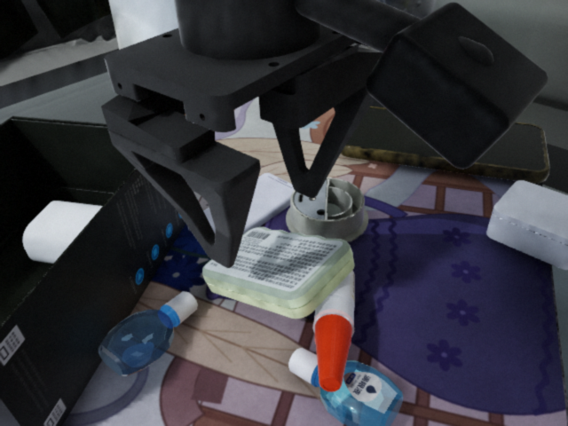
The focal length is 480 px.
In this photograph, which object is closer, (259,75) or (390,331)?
(259,75)

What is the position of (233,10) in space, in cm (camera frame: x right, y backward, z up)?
(-1.7, -16.4, 6.9)

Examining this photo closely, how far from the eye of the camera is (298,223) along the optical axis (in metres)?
0.321

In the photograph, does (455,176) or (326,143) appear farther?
(455,176)

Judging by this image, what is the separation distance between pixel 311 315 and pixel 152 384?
3.62 inches

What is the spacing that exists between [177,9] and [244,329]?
0.166 metres

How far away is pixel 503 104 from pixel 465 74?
0.013m

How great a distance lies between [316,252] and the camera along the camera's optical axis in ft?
0.854

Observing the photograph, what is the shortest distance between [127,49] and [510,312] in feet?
0.775

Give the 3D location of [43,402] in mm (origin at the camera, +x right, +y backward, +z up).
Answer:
(-105, -212, -83)

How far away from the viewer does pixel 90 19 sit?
33.02 inches

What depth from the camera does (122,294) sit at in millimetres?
268

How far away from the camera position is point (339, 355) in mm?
219

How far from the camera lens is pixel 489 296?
0.279 m

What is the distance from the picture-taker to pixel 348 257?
258 millimetres

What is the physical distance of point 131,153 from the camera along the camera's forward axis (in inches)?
7.63
